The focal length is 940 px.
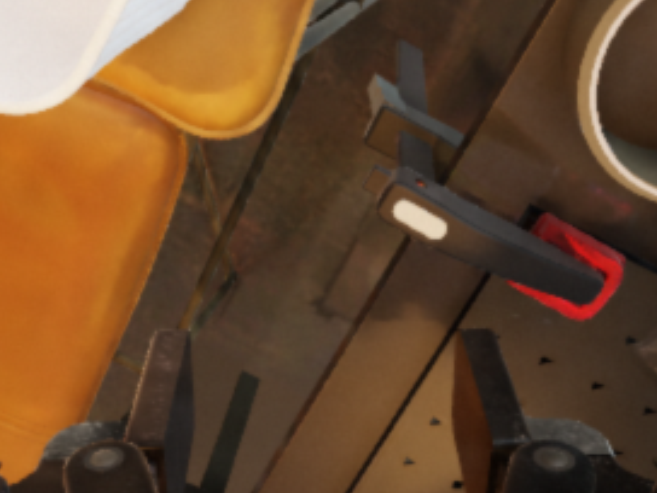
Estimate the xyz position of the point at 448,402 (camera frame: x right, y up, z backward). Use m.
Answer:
(0.053, -0.069, -0.415)

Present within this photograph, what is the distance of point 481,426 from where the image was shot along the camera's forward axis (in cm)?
14.9

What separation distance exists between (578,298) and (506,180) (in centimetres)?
5.5

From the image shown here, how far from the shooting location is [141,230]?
46.8cm

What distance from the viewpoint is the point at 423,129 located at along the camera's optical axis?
0.420 metres

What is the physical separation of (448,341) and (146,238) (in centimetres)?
16.6

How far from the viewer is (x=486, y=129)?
37.3 cm

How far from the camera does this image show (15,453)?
54.7 cm

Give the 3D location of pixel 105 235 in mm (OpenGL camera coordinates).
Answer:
(-112, 5, -466)

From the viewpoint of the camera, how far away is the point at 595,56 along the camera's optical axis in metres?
0.311

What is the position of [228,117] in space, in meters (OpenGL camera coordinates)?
(-0.044, 0.057, -0.414)

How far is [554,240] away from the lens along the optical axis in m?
0.364

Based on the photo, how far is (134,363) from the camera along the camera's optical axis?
3.278 feet

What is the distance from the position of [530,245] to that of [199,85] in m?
0.157

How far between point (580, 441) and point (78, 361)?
0.413 metres

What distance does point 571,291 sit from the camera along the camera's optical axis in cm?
36.3
